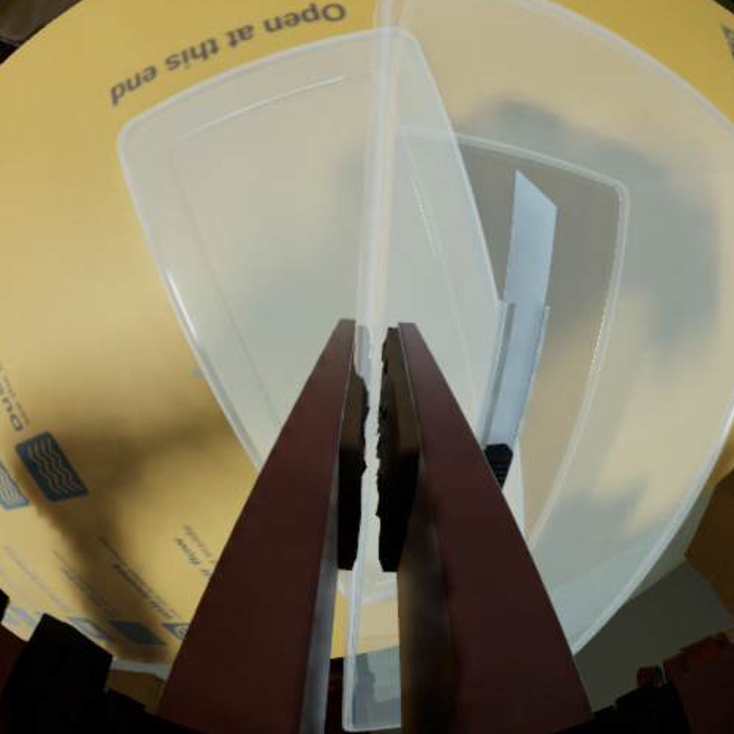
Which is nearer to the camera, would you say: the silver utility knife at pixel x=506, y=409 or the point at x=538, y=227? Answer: The point at x=538, y=227.
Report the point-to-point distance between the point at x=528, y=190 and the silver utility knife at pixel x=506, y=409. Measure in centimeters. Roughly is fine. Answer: Approximately 8 centimetres.
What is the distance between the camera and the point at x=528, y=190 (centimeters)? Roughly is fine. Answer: Approximately 10 centimetres.
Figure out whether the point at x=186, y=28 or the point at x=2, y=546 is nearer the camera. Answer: The point at x=186, y=28.
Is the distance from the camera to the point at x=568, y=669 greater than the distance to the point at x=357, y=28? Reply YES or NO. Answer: NO.
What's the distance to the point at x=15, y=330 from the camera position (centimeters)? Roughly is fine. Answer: Approximately 12 centimetres.
